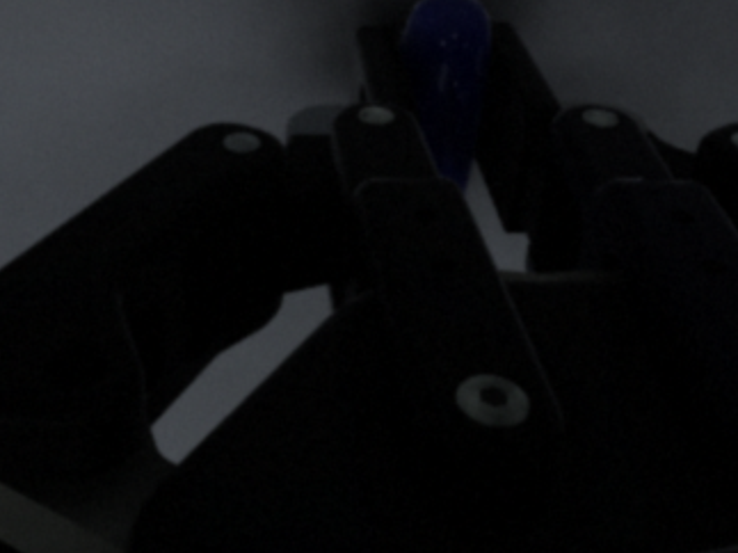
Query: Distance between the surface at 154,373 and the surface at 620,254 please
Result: approx 55 mm
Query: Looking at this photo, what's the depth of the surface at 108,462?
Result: Depth: 84 mm.
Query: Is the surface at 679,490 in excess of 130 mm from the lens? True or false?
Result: False.
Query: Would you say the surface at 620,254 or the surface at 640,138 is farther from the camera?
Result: The farther one is the surface at 640,138.
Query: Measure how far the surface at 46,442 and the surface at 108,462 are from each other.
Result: Best guess: 6 mm.
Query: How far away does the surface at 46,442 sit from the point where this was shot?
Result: The depth is 81 mm.
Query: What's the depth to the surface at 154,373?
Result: It's 111 mm away.
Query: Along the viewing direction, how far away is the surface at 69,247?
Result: Roughly 98 mm from the viewpoint.
